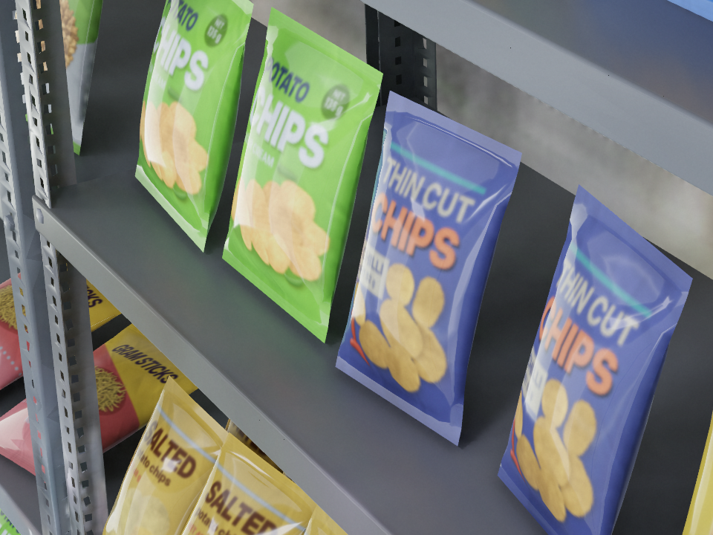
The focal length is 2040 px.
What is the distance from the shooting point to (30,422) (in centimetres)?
188.7

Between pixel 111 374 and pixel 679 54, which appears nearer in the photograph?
pixel 679 54

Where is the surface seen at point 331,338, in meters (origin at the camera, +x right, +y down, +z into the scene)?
(-0.018, 0.052, 1.499)

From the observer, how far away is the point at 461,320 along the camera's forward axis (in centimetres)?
133.3

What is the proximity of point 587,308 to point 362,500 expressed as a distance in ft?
0.699

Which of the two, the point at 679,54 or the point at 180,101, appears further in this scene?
the point at 180,101

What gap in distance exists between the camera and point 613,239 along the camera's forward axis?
1207mm

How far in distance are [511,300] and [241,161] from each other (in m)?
0.229

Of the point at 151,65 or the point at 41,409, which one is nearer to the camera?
the point at 151,65

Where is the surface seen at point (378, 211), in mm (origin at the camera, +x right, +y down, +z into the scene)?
(15, -38, 1377)

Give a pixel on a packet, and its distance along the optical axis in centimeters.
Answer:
(310,137), 145.7 centimeters

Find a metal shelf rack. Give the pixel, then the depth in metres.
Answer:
(82,510), 1.892 metres

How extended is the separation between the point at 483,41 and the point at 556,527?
36.2 cm

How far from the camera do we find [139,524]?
1798mm

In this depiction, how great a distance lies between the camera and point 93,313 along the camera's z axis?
2225mm

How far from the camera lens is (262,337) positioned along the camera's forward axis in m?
1.503

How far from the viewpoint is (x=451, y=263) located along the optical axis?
1.325 meters

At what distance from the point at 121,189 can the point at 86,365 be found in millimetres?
183

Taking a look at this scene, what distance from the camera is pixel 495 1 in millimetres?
1021
